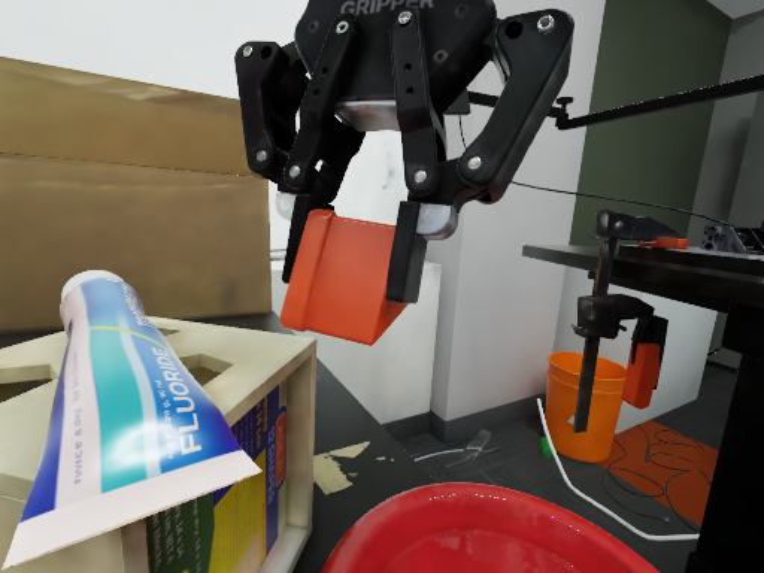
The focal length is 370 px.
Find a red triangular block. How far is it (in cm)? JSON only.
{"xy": [354, 285], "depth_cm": 14.0}
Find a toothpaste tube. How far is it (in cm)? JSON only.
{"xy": [151, 406], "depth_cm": 11.0}
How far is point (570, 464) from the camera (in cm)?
151.2
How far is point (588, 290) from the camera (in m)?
1.84
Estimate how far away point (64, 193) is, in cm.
57.5
